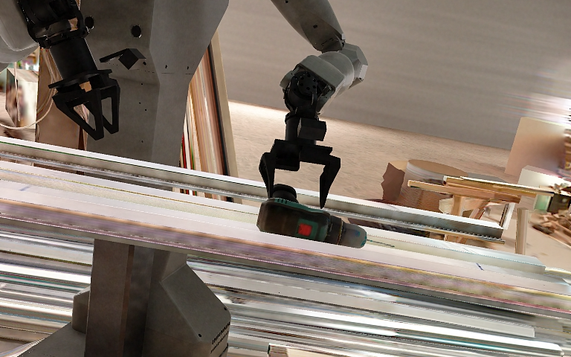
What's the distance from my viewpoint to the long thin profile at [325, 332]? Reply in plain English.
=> The long thin profile at [325, 332] is at a depth of 1.98 m.
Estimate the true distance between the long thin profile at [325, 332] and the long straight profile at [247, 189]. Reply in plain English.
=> Going straight from the long thin profile at [325, 332] to the long straight profile at [247, 189] covers 1.13 m.
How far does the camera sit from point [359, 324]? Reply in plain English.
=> Point [359, 324] has a depth from the camera of 2.01 m.
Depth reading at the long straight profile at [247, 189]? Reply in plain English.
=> The distance between the lens and the long straight profile at [247, 189] is 1.05 m.
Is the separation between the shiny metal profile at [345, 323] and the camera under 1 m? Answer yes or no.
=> No
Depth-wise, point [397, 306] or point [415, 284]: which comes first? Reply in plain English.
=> When point [397, 306] and point [415, 284] are compared by distance to the camera, the closer is point [415, 284].
